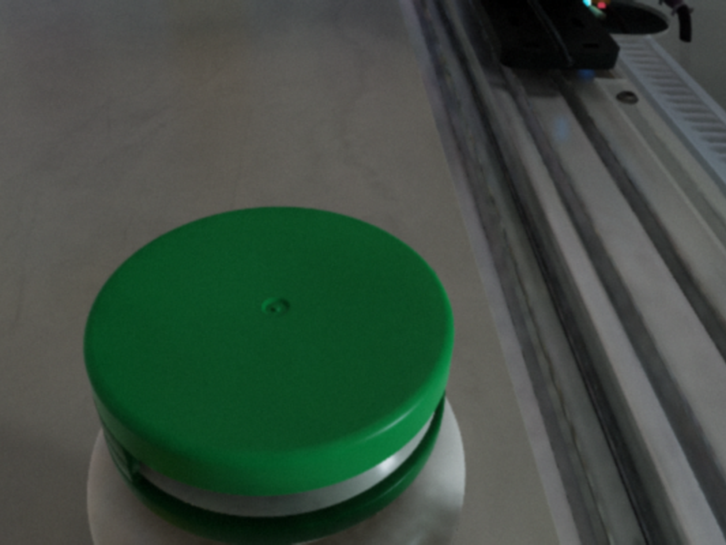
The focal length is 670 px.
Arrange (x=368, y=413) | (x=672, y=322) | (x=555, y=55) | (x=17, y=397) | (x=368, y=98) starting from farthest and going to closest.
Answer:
(x=555, y=55) > (x=368, y=98) > (x=672, y=322) > (x=17, y=397) > (x=368, y=413)

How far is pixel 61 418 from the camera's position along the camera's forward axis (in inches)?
7.49

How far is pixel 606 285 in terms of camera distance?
0.853 ft

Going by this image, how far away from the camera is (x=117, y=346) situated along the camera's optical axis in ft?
0.223

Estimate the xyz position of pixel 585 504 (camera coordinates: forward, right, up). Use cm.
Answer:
(20.8, 7.0, -7.3)

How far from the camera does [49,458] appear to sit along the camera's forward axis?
18.0 cm

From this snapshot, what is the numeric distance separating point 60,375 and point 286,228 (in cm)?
14.7

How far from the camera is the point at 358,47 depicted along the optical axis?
0.405 meters

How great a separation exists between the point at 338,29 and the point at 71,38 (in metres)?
0.157

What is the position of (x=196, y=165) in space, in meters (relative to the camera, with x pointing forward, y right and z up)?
(0.294, -0.072, 0.047)

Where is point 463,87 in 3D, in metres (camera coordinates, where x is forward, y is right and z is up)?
(0.416, 0.063, 0.115)

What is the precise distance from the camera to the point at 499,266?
29.7 cm

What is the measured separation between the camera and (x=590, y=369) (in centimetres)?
24.4

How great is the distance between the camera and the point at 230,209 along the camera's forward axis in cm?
27.1

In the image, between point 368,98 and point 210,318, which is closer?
point 210,318

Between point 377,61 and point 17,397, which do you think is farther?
point 377,61

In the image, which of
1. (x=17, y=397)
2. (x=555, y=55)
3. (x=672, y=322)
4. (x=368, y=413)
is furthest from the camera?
(x=555, y=55)

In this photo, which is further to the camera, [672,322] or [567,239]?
[567,239]

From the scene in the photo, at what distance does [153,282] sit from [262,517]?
1.11 inches

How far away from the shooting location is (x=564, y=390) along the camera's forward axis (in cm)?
23.1

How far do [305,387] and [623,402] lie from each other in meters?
0.168

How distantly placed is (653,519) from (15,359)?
19.8cm
